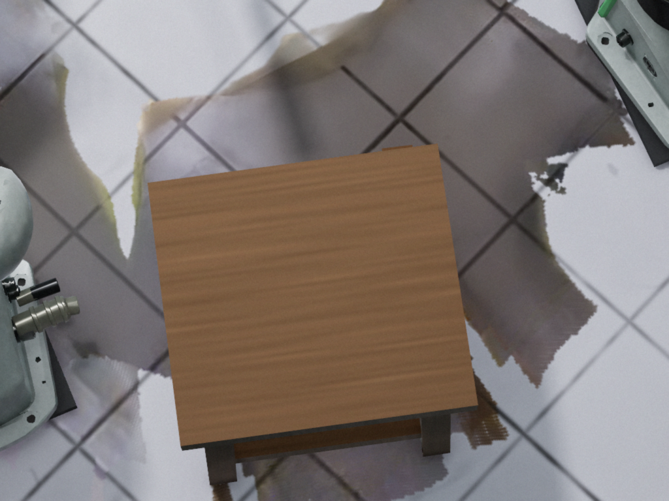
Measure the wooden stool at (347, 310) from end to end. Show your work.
Physical span ≈ 25.0 cm
Opposite edges: (166, 336), (461, 294)
Apparent span = sqrt((461 - 166)^2 + (336 - 294)^2) = 298 px
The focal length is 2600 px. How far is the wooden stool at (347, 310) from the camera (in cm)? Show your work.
Depth = focal length * physical span / apparent span = 2600 * 25.0 / 298 = 218.1 cm
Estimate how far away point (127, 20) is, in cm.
257.2
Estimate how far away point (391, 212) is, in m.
2.209
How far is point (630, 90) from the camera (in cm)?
251.7
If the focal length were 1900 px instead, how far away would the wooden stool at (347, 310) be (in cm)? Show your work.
Depth = focal length * physical span / apparent span = 1900 * 25.0 / 298 = 159.4 cm
